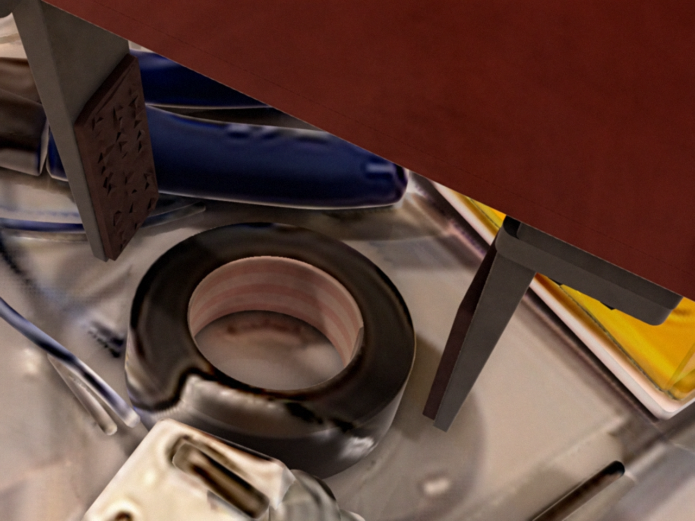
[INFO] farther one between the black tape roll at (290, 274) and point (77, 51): the black tape roll at (290, 274)
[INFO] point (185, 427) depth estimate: 21.9 centimeters
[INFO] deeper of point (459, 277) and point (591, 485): point (459, 277)
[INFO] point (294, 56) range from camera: 14.7 centimeters
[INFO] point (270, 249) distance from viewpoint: 28.0 centimeters
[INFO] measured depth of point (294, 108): 15.6 centimeters
